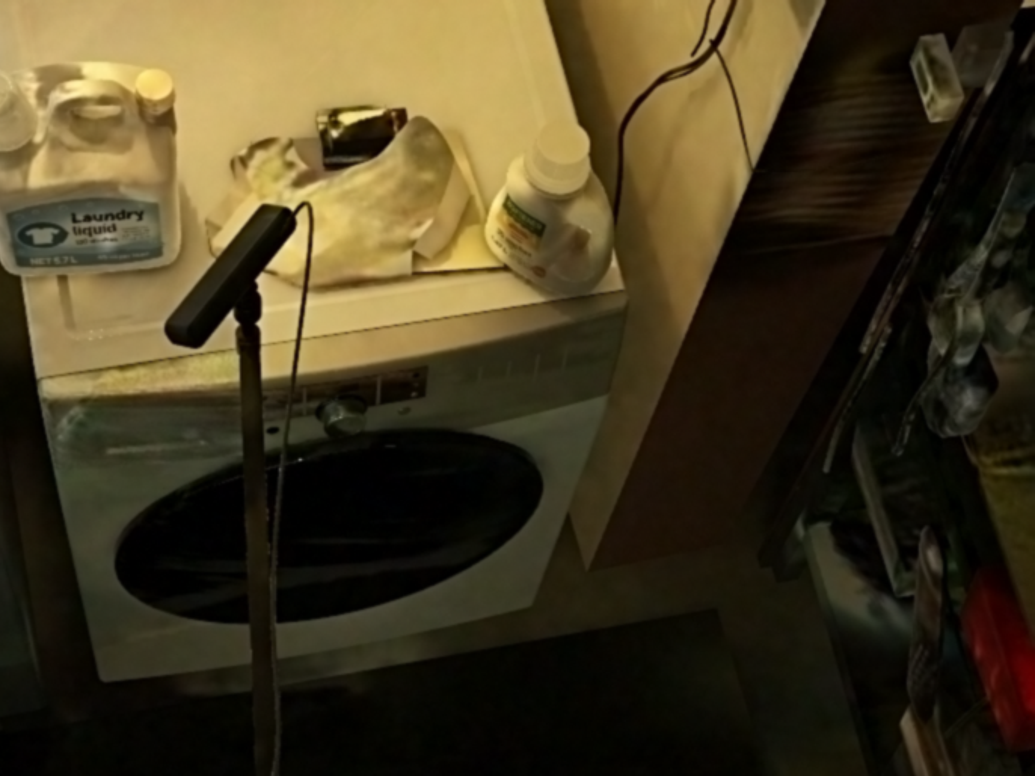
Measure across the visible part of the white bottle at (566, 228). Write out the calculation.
Real size ≈ 14.6 cm
Endpoints: (492, 206), (613, 243)
Size in pixels = √((613 − 492)² + (243 − 206)²) = 127 px
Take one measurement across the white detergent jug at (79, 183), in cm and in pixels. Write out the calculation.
Real size ≈ 24.1 cm
Endpoints: (74, 61), (83, 273)
Size in pixels = √((83 − 74)² + (273 − 61)²) = 212 px
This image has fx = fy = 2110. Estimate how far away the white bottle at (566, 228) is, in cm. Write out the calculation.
Depth = focal length × real size / size in pixels = 2110 × 14.6 / 127 = 242.6 cm
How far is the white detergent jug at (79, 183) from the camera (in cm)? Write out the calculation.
Depth = focal length × real size / size in pixels = 2110 × 24.1 / 212 = 239.9 cm
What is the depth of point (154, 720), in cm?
322.1
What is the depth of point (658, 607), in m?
3.37
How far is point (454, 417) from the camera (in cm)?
252.4
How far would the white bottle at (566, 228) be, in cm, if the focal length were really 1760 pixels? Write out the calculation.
Depth = focal length × real size / size in pixels = 1760 × 14.6 / 127 = 202.3 cm
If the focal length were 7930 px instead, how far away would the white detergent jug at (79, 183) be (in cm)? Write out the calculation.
Depth = focal length × real size / size in pixels = 7930 × 24.1 / 212 = 901.5 cm
